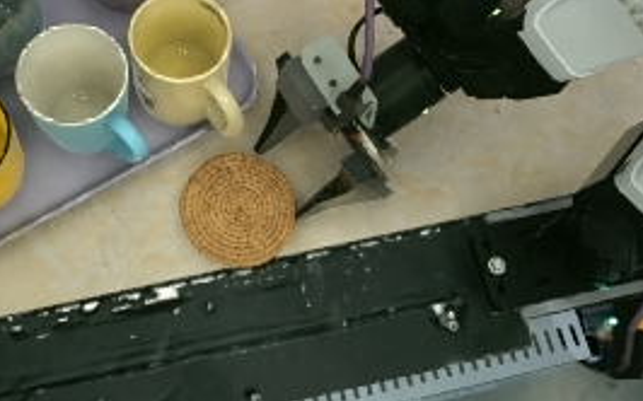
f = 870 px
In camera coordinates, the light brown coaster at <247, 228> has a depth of 28.4 in.
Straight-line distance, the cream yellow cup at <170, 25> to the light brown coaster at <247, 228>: 7.2 in.
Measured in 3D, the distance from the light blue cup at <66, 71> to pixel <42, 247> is 5.8 in.
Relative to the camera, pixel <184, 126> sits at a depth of 29.2 in.
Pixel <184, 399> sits 26.7 in from the camera.
